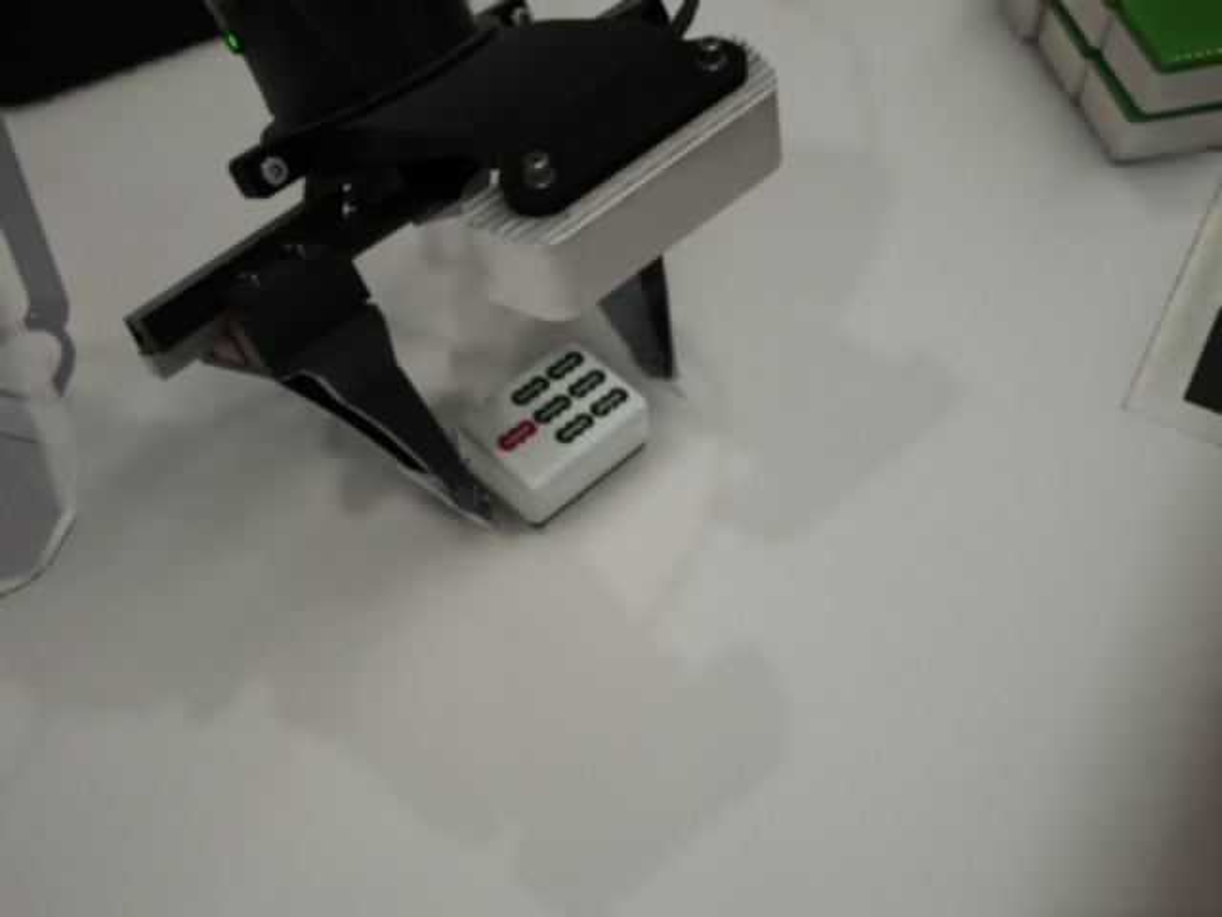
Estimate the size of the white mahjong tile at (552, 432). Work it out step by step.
Real span ≈ 4.8 cm
Opposite edges: (485, 485), (622, 378)
Span in pixels = sqrt((622 - 485)^2 + (485 - 378)^2) = 174 px
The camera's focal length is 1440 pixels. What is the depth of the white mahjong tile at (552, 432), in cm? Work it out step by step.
Distance = focal length * real span / span in pixels = 1440 * 4.8 / 174 = 39.7 cm
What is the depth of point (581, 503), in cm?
40.6
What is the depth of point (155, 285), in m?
0.457
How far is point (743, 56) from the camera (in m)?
0.295
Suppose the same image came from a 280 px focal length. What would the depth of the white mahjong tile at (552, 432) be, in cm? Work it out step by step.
Distance = focal length * real span / span in pixels = 280 * 4.8 / 174 = 7.7 cm
